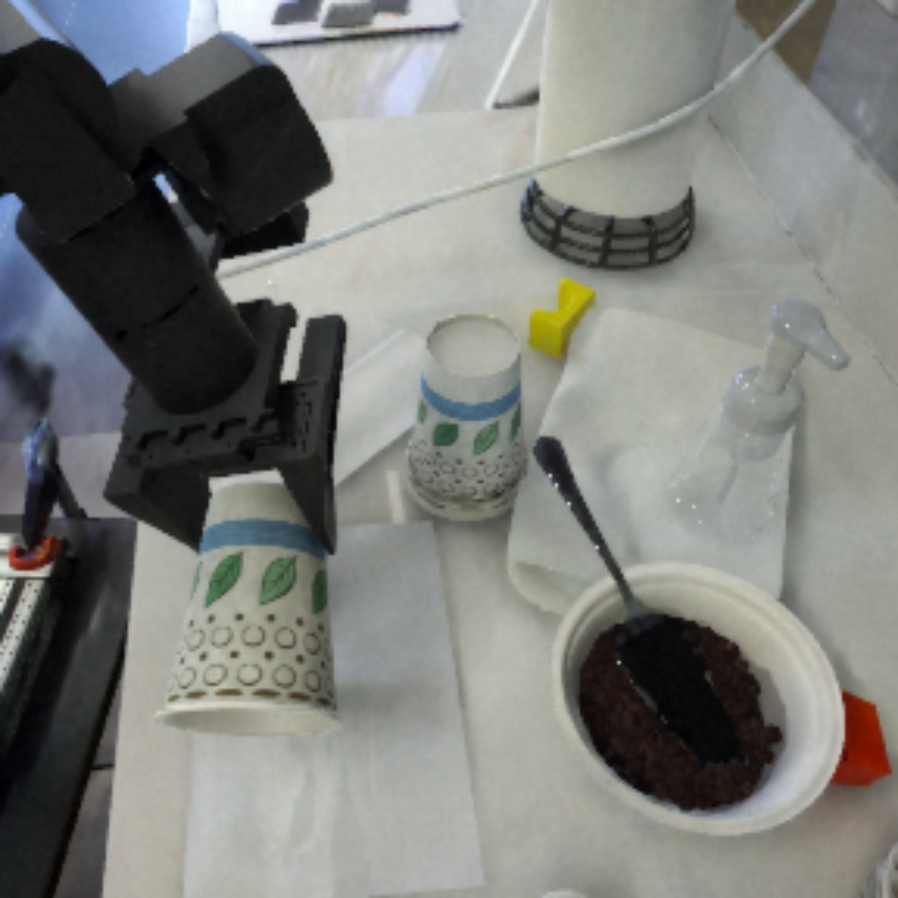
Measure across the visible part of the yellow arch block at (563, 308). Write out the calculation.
Actual size ≈ 6.7 cm
Opposite edges: (539, 348), (580, 283)
Apparent size = √((580 - 539)² + (348 - 283)²) = 77 px
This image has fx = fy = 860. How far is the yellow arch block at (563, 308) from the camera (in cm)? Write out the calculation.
Distance = focal length · actual size / apparent size = 860 · 6.7 / 77 = 74.8 cm
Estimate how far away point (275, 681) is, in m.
0.389
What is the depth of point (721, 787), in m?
0.459
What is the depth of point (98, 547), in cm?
70.6
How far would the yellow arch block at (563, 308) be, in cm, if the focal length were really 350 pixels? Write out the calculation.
Distance = focal length · actual size / apparent size = 350 · 6.7 / 77 = 30.5 cm
